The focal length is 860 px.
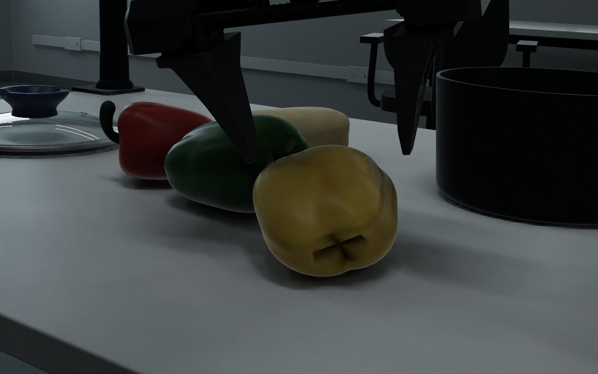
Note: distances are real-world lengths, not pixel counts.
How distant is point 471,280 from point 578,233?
129 mm

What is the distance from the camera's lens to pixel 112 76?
1.09m

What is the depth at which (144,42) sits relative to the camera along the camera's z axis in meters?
0.45

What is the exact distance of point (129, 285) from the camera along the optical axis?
42.4 cm

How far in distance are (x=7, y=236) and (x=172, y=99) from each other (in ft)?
1.90

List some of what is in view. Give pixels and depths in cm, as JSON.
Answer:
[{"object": "yellow bell pepper", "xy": [352, 221], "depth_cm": 41.9}]

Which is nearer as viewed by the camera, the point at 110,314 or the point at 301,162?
the point at 110,314

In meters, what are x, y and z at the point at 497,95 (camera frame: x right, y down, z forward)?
(0.127, -0.058, 0.547)

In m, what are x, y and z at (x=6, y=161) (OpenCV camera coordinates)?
(-0.235, -0.021, 0.690)

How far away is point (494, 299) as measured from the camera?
423 millimetres

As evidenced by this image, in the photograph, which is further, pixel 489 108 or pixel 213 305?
pixel 489 108

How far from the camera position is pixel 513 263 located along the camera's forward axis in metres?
0.48

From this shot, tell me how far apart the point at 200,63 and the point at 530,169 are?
22.8cm

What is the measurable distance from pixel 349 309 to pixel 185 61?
0.15 meters

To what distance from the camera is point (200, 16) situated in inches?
17.74

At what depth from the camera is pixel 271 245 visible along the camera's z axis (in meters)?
0.44

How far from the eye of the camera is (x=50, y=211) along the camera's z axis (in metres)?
0.55

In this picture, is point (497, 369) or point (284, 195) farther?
point (284, 195)
